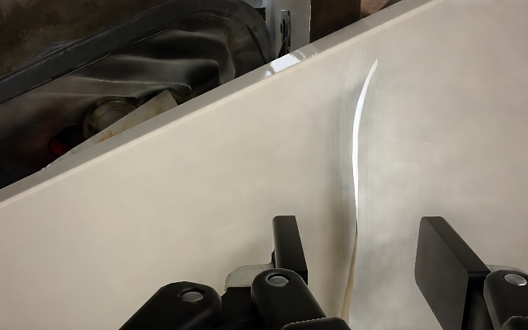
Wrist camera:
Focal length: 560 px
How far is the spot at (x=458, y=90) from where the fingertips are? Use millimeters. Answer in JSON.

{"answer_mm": 58}

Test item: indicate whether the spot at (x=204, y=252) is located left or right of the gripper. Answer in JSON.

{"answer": "left"}

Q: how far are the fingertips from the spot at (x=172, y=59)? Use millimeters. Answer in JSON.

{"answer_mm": 402}

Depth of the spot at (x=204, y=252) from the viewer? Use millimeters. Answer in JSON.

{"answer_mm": 186}

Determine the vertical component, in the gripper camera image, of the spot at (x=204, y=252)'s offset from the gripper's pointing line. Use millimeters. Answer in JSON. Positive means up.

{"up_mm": -10}

